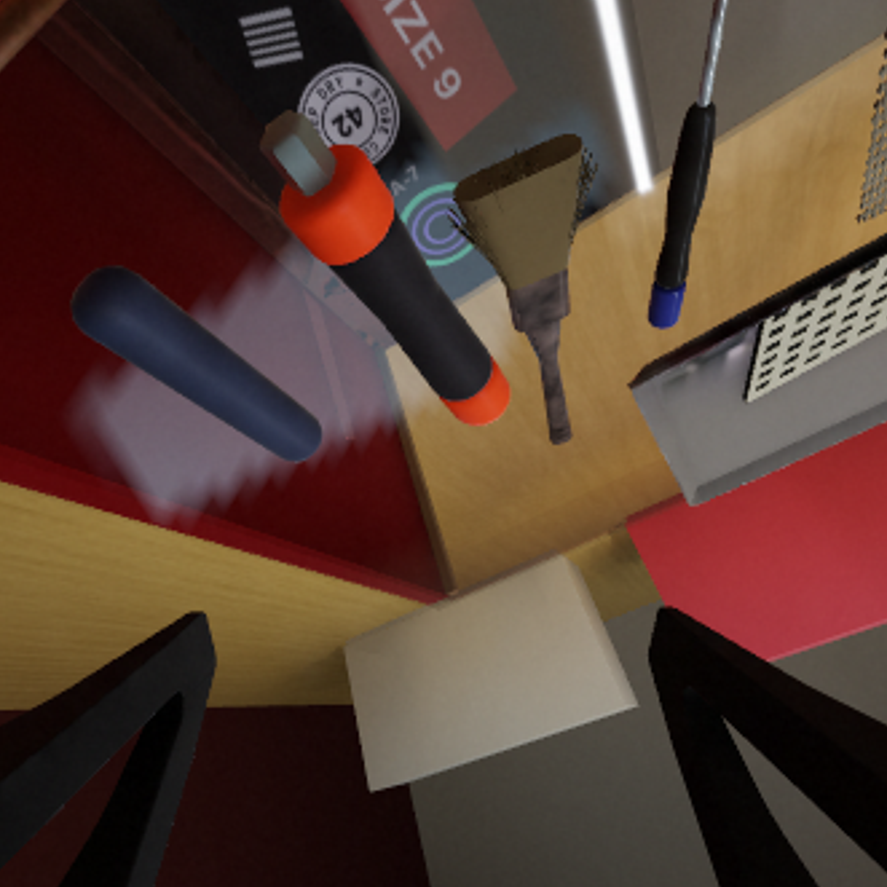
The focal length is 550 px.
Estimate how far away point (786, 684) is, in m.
0.076
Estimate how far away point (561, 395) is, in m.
0.278
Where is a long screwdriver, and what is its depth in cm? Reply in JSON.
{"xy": [681, 215], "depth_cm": 19.7}
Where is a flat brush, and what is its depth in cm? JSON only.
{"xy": [537, 207], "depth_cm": 17.7}
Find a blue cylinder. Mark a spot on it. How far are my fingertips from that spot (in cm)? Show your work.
Where the fingertips would meet: pixel (432, 633), depth ≈ 11.1 cm
Blue cylinder: pixel (121, 328), depth ≈ 16.0 cm
Ahead = object depth - fingertip depth = 16.0 - 11.1 = 4.9 cm
Right of the fingertips ≈ -9.0 cm
Down from the fingertips ≈ -7.3 cm
Straight-line distance = sqrt(ahead^2 + right^2 + down^2) = sqrt(4.9^2 + (-9.0)^2 + (-7.3)^2) = 12.6 cm
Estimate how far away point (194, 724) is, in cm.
10.2
